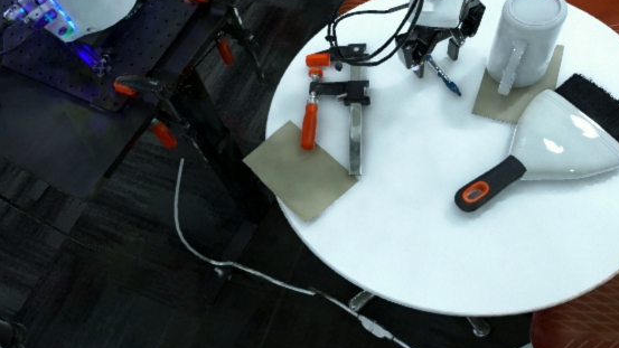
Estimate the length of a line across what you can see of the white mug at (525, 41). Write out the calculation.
Real size ≈ 8.7 cm
Edges: (495, 30), (552, 51)
Size in pixels = √((552 - 495)² + (51 - 30)²) = 61 px
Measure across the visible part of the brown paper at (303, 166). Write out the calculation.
Real size ≈ 10.8 cm
Edges: (275, 194), (323, 148)
Size in pixels = √((323 - 275)² + (194 - 148)²) = 66 px
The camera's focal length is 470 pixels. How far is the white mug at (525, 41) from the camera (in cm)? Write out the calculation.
Distance = focal length · real size / size in pixels = 470 · 8.7 / 61 = 67.0 cm
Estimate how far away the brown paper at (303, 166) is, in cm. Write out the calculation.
Distance = focal length · real size / size in pixels = 470 · 10.8 / 66 = 76.9 cm
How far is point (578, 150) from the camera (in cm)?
64.9
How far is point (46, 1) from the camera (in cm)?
75.4
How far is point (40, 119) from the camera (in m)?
0.782
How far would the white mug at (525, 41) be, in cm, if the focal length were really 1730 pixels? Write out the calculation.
Distance = focal length · real size / size in pixels = 1730 · 8.7 / 61 = 246.7 cm
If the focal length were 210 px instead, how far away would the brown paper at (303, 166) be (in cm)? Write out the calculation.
Distance = focal length · real size / size in pixels = 210 · 10.8 / 66 = 34.4 cm
